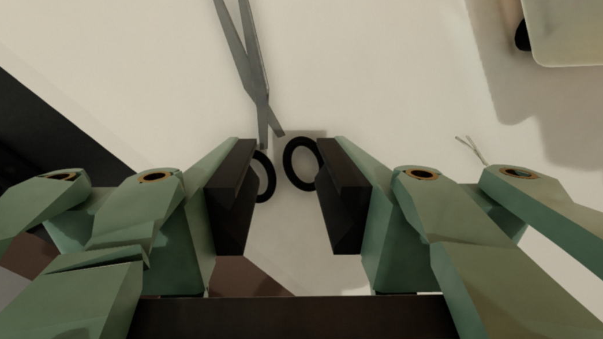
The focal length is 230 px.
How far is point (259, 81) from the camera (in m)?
0.11
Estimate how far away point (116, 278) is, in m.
0.02
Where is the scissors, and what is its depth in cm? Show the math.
Location: (259, 84)
Edge pixels: (234, 60), (260, 52)
Size in pixels = sqrt((260 - 234)**2 + (60 - 52)**2) = 27 px
True size ~ 1.3 cm
Depth = focal length * true size / size in pixels = 230 * 1.3 / 27 = 11.1 cm
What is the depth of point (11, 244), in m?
1.09
